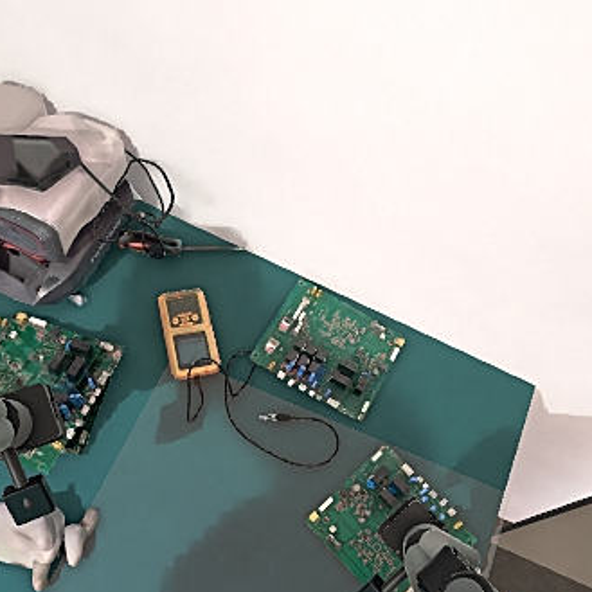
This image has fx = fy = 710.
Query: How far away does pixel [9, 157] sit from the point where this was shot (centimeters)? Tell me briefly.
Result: Maybe 99.0 cm.
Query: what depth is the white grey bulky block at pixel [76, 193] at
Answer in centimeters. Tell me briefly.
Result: 103.5 cm from the camera.
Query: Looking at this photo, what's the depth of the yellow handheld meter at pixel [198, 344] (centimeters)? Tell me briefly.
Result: 109.9 cm from the camera.
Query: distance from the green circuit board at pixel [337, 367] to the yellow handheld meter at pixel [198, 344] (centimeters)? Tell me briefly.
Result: Looks like 21.7 cm.
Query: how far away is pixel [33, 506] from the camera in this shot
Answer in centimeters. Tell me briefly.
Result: Maybe 82.2 cm.
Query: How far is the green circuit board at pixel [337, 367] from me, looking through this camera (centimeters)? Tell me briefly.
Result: 113.7 cm or so.
